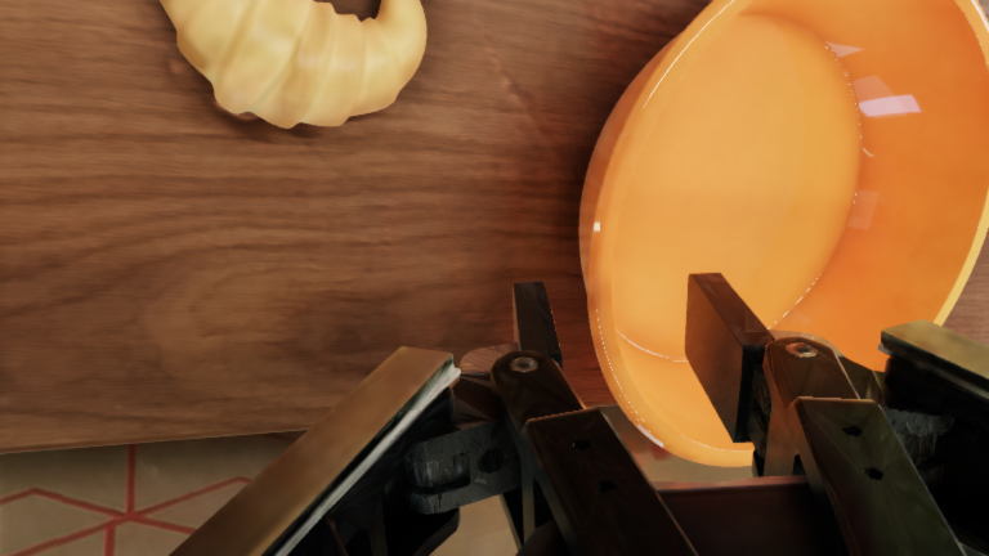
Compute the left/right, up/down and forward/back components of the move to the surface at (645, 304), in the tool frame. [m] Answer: Right: 0.03 meters / down: 0.03 meters / forward: 0.08 meters.
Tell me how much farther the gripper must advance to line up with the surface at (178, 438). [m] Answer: 0.02 meters.
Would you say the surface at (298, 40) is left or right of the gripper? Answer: Left.
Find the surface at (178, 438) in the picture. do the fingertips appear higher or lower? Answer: Higher.
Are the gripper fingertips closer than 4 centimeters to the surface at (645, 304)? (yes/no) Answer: No.
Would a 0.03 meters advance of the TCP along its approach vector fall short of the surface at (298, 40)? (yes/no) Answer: No.
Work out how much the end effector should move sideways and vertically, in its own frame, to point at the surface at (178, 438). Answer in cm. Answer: Left: 11 centimeters / down: 5 centimeters.
